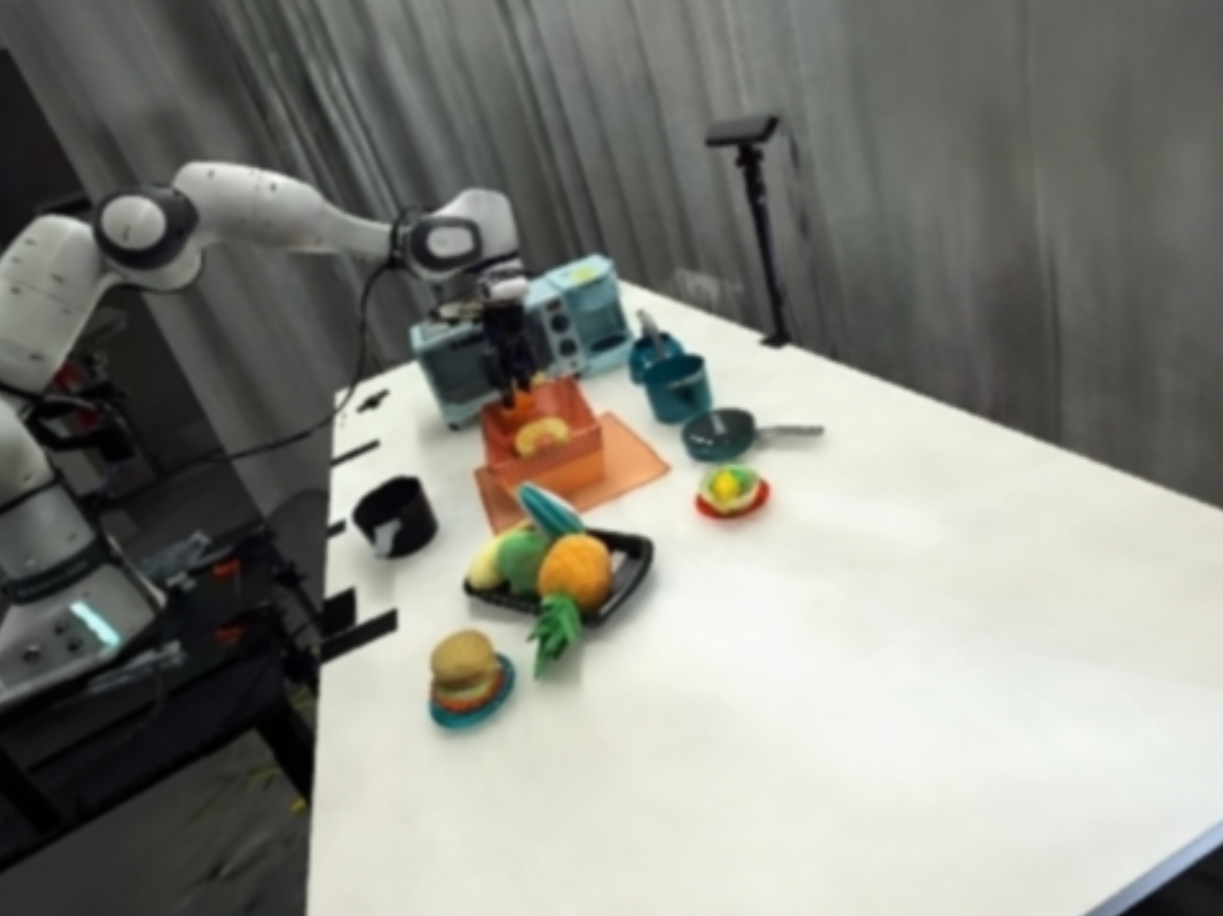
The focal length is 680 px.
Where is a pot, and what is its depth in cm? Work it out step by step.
Location: (396, 522)
Endpoints: (364, 535), (430, 502)
Apparent size = √((430 − 364)² + (535 − 502)²) = 74 px
Physical size ≈ 10.8 cm
Distance from the camera = focal length × physical size ÷ apparent size = 680 × 10.8 ÷ 74 = 99.2 cm
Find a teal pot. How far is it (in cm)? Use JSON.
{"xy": [685, 401], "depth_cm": 112.8}
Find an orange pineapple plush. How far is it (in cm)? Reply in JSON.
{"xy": [576, 584], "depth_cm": 76.1}
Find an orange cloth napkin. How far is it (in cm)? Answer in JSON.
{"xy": [630, 455], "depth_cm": 110.9}
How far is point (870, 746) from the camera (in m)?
0.559
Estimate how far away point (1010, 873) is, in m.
0.454
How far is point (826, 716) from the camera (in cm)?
59.5
